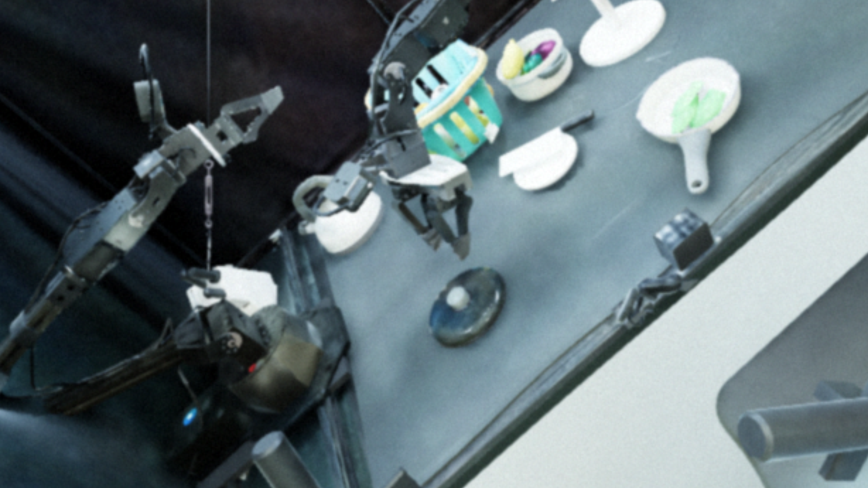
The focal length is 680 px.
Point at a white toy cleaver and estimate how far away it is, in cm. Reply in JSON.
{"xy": [519, 156], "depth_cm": 97.7}
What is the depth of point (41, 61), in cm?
113.5
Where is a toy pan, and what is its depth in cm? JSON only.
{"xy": [649, 113], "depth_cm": 84.6}
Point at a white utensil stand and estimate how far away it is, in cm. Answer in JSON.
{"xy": [601, 43], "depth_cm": 104.8}
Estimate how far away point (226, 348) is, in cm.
86.6
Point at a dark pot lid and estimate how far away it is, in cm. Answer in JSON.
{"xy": [450, 310], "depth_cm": 84.4}
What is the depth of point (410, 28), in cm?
73.0
